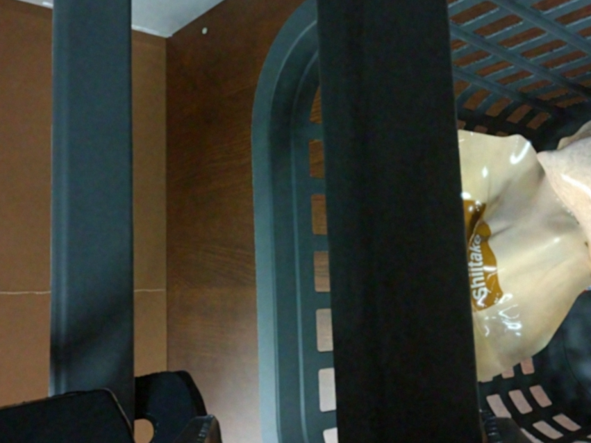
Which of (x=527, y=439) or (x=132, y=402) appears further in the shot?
(x=132, y=402)

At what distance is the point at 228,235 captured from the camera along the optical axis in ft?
3.02

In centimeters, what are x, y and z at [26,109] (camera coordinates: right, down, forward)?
(-38.9, -16.2, 94.0)

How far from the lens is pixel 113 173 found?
16.4 cm

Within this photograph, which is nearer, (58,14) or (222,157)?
(58,14)

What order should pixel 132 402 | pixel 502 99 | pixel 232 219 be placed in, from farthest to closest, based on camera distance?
1. pixel 232 219
2. pixel 502 99
3. pixel 132 402

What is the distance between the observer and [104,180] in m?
0.16

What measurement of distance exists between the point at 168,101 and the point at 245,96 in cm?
23.5

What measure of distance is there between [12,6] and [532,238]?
0.86 metres

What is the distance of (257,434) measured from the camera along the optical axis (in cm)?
84.2

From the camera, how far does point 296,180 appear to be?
0.39 meters

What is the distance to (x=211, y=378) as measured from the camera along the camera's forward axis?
93.7 cm

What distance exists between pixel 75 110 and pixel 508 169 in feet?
0.94

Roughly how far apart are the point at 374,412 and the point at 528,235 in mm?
300

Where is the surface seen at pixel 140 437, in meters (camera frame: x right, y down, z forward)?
(-0.236, 0.329, 1.001)

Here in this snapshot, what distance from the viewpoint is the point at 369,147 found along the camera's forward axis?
0.07m

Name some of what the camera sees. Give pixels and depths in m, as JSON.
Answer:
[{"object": "grey plastic basket", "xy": [368, 111], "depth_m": 0.076}]

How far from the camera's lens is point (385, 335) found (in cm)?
7.3
